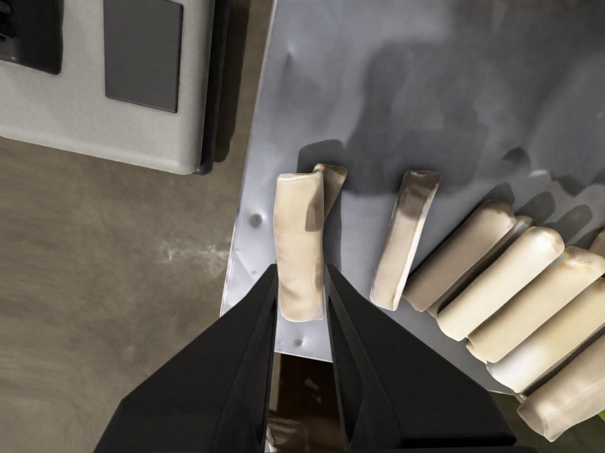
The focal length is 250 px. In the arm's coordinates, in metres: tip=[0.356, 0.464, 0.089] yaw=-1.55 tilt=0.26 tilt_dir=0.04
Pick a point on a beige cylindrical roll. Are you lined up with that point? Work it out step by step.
Beige cylindrical roll: pixel (301, 284)
Going straight down, the gripper lands at: (300, 248)
Error right in the picture: about -0.001 m
Error up in the picture: about -0.025 m
Picture right, in the arm's axes = (cos(yaw), sin(yaw)) = (cos(-1.55), sin(-1.55)) = (0.021, -1.000)
Picture up, in the arm's axes = (-sin(yaw), cos(yaw)) = (1.000, 0.021)
Move = error right * picture right + error up * picture up = -0.001 * (0.021, -1.000) + (-0.025) * (1.000, 0.021) = (-0.025, 0.000) m
New position = tip + move = (0.356, 0.464) + (-0.025, 0.000) = (0.331, 0.464) m
Length of the move = sqrt((-0.025)^2 + 0.000^2) = 0.025 m
Lined up (within 0.02 m)? 0.025 >= 0.02, so no
